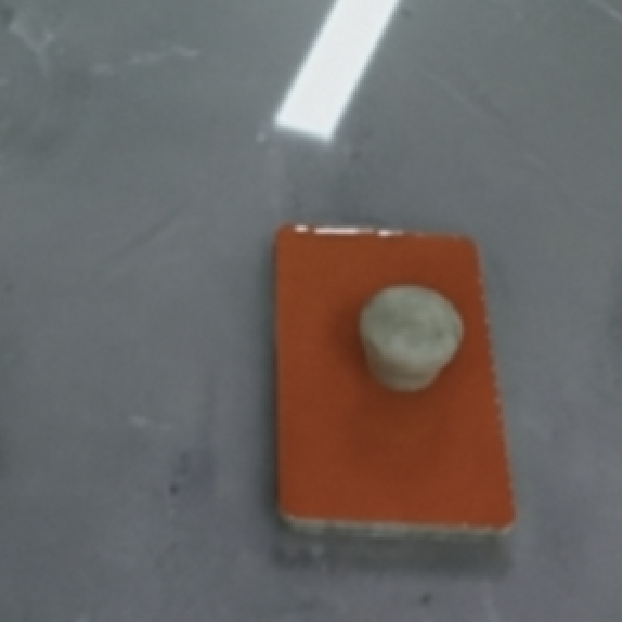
I need the actual distance from the spot at pixel [532, 295] to the spot at pixel [280, 198], not the on-screen one. Use inches.

Looks like 1.6 in.

Checking: how far is the spot at pixel [291, 278] from the spot at pixel [540, 133]? Use inches.

Best guess: 2.3 in.

Could you estimate how far the spot at pixel [540, 133] is from the camera? Use inches.

9.9 in.

